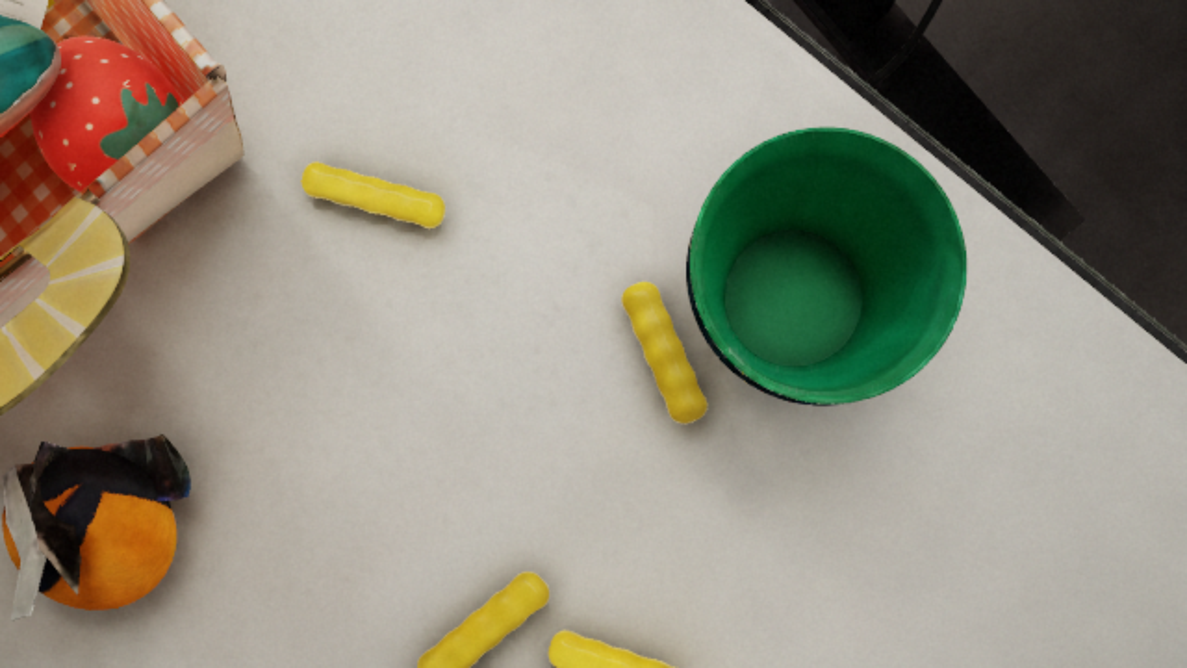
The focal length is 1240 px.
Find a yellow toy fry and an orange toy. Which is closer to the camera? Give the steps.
Yellow toy fry: pixel (405, 203), depth ≈ 44.6 cm
Orange toy: pixel (93, 531), depth ≈ 39.8 cm
Compare the depths: 39.8 < 44.6
Closer to the camera: orange toy
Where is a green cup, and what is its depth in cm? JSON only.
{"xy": [826, 231], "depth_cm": 42.8}
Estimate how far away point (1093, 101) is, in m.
1.334
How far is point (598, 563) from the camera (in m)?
0.441
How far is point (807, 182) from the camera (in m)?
0.396
